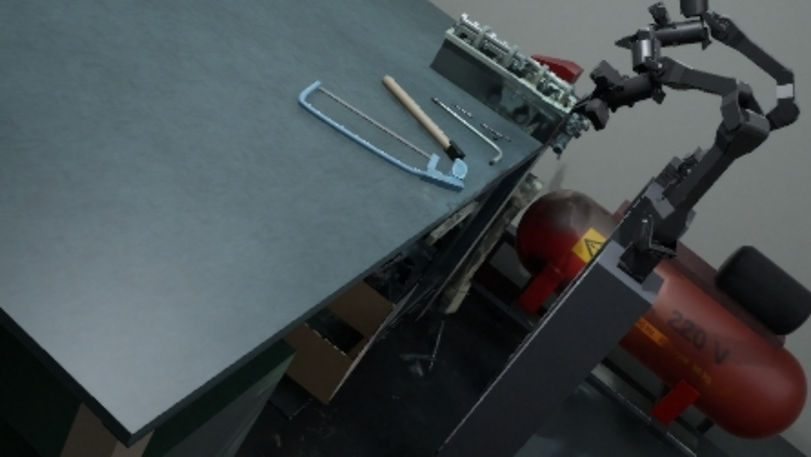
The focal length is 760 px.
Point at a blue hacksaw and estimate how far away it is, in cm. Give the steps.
Pixel: (446, 181)
Edge pixels: (301, 93), (463, 182)
Size in pixels = √((463 − 301)² + (182 − 93)²) = 185 px
True size ≈ 36.1 cm
Depth = focal length × true size ÷ size in pixels = 760 × 36.1 ÷ 185 = 148.3 cm
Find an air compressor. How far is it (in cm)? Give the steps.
Pixel: (719, 315)
Edge pixels: (708, 418), (723, 264)
Size in pixels = √((723 − 708)² + (418 − 264)²) = 155 px
True size ≈ 51.8 cm
Depth = focal length × true size ÷ size in pixels = 760 × 51.8 ÷ 155 = 254.0 cm
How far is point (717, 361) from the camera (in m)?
2.429
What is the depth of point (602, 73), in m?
1.678
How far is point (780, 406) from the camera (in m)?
2.400
